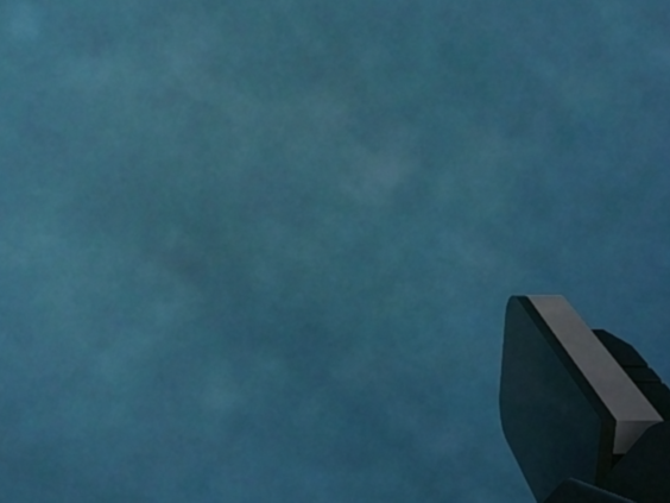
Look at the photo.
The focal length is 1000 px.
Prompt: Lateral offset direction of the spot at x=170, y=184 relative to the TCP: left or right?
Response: left

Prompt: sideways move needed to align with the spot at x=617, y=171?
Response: 11.0 cm right

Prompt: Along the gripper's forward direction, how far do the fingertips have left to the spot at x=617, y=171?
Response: about 12.7 cm

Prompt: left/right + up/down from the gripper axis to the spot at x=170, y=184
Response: 1.3 cm left, 1.3 cm down

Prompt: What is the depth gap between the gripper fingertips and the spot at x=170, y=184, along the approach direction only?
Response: about 12.2 cm

